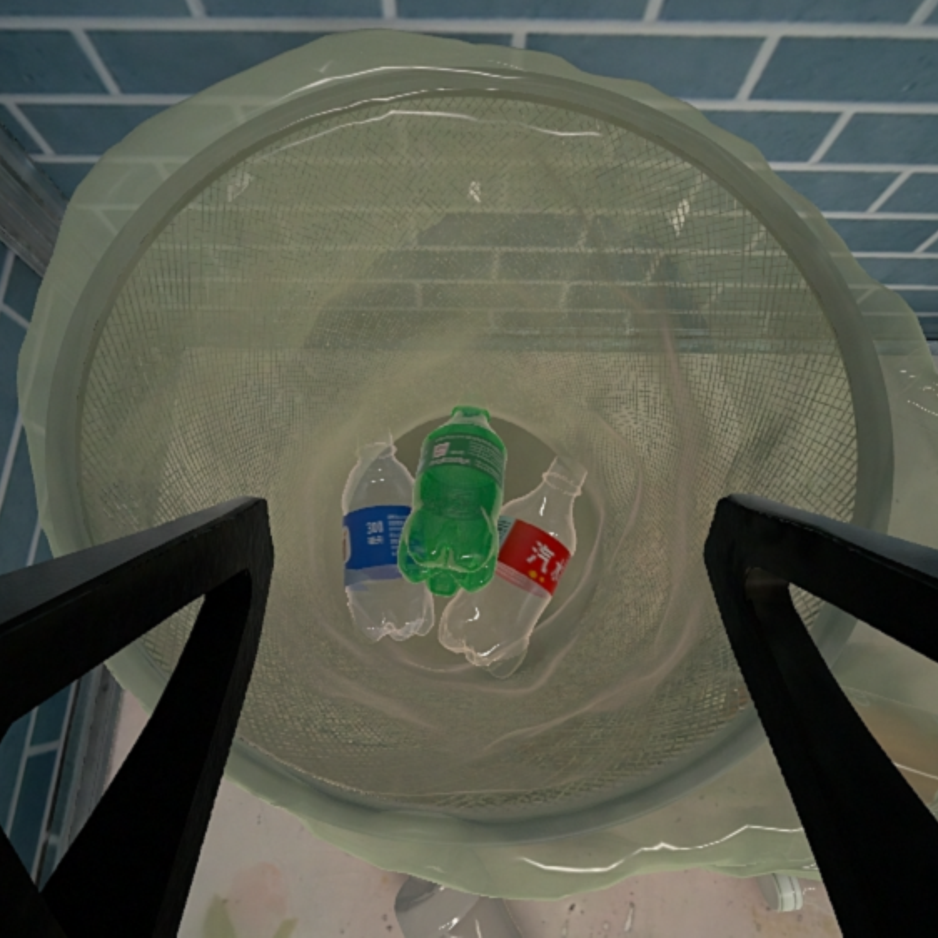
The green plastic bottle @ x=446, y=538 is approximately 5.9 cm in width.
